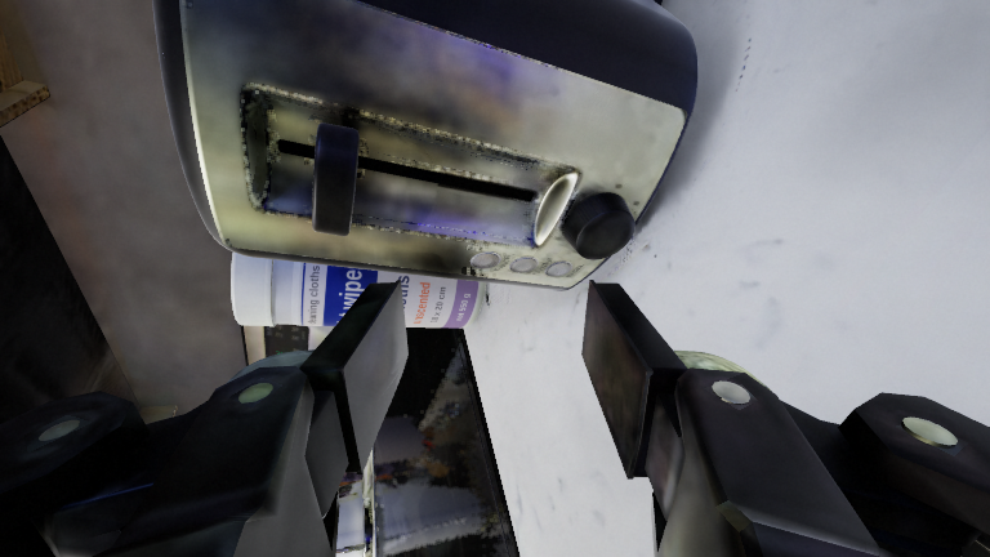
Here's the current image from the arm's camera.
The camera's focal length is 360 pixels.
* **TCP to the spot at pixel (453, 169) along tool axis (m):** 0.058
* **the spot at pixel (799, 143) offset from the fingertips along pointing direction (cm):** 5.0
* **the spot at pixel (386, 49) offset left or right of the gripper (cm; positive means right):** -3.0
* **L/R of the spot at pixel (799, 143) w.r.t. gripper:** right
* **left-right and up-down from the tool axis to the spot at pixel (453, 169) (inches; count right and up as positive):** (-0.6, 1.2)
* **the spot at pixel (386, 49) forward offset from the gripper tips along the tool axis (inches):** 1.3
